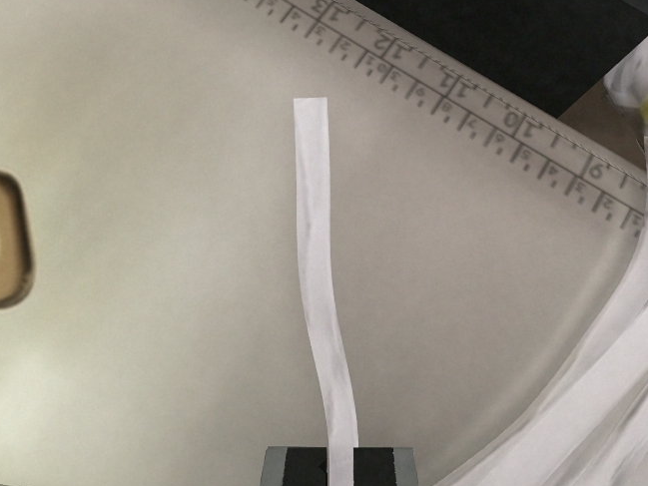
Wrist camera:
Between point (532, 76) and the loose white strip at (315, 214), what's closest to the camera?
Going with the loose white strip at (315, 214).

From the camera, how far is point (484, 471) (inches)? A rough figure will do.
The depth is 7in.

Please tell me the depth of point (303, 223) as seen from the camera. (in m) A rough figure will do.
Roughly 0.14m.

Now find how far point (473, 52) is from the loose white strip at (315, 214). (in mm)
Approximately 184mm.

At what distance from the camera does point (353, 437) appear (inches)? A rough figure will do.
I'd estimate 5in.

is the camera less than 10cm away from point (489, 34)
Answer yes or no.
No.

